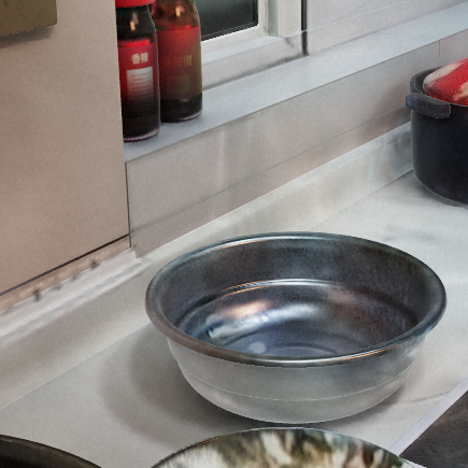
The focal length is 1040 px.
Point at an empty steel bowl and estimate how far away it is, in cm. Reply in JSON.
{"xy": [213, 303], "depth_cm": 87.3}
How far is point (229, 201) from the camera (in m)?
1.028
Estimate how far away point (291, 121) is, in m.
1.097
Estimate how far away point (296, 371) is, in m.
0.706
